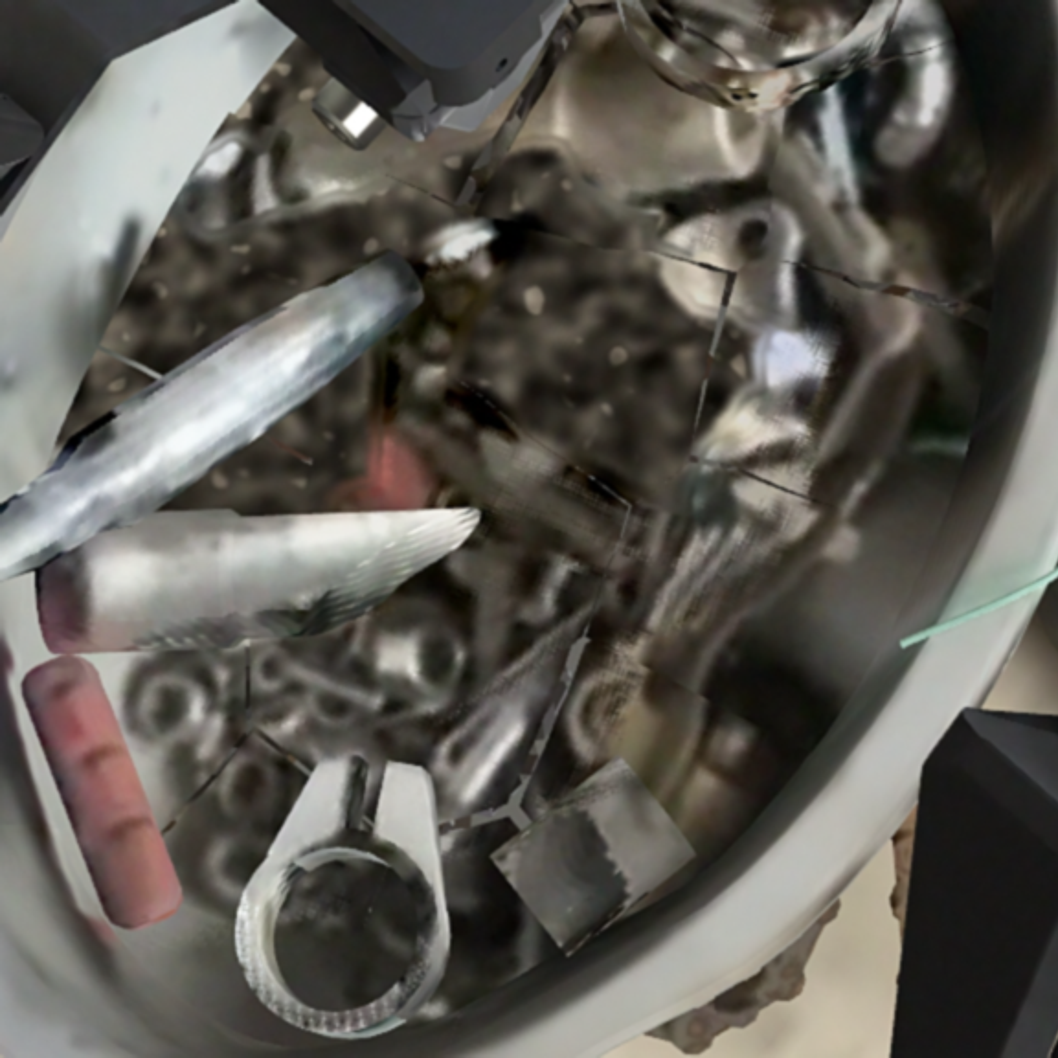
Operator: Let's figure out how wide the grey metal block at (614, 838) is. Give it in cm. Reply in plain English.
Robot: Best guess: 2.8 cm.
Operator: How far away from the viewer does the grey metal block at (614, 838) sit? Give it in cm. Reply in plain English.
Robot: 53.4 cm or so.
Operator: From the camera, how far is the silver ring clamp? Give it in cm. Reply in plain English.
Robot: 54.5 cm from the camera.
